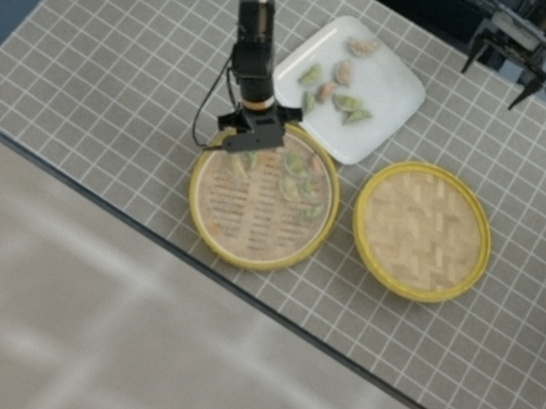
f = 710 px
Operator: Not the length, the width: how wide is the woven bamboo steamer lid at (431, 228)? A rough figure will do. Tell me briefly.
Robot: Looks like 0.3 meters.
